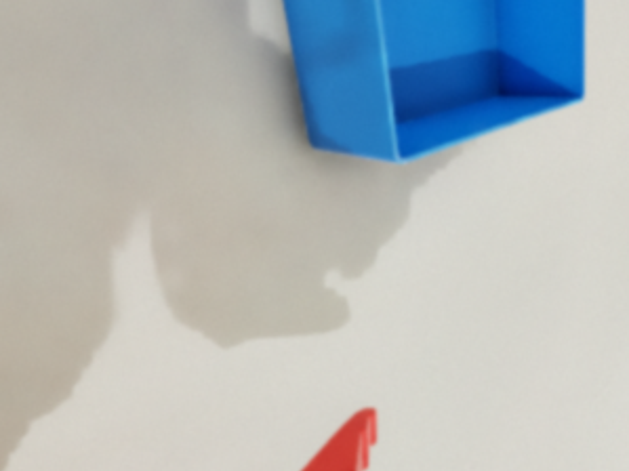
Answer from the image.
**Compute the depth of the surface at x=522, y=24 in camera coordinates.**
21.3 centimetres

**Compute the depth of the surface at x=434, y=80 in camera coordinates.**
20.9 centimetres

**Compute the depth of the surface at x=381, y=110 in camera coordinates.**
14.7 centimetres

